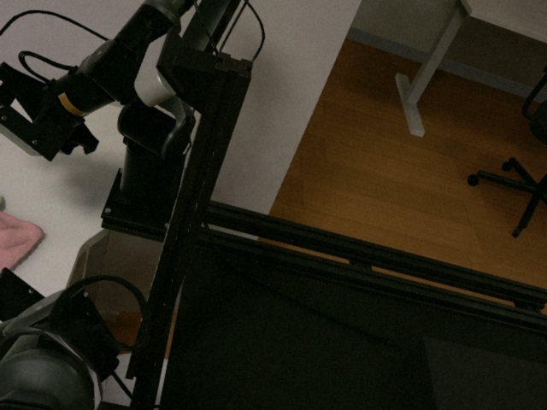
Question: i need the depth for pixel x=218, y=378
(A) 21.1 inches
(B) 45.8 inches
(C) 31.1 inches
Answer: C

Question: What depth does the camera see pixel x=291, y=273 at?
(A) 54.9 inches
(B) 38.8 inches
(C) 27.5 inches
Answer: B

Question: Next: pixel x=380, y=356 or pixel x=275, y=61, which is closer to the camera?
(A) pixel x=380, y=356
(B) pixel x=275, y=61
Answer: A

Question: Depth reading at pixel x=220, y=318?
(A) 55.1 inches
(B) 34.1 inches
(C) 21.1 inches
Answer: B

Question: Which is closer to the camera if you compare pixel x=43, y=32 and pixel x=125, y=319?
(A) pixel x=43, y=32
(B) pixel x=125, y=319
Answer: A

